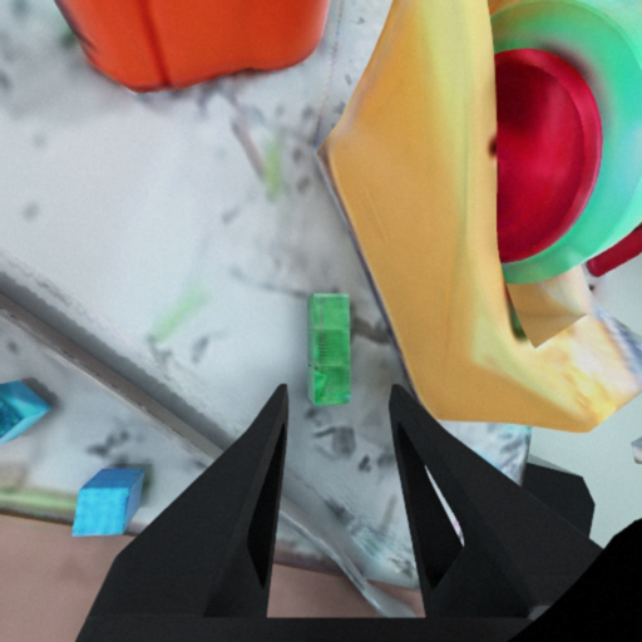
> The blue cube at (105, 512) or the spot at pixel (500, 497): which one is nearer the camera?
spot at pixel (500, 497)
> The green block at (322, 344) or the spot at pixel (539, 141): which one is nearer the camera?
spot at pixel (539, 141)
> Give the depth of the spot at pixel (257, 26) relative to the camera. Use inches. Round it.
6
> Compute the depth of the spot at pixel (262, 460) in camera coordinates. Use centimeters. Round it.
8
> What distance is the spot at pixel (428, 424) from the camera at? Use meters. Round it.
0.09
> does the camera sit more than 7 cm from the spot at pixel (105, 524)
yep
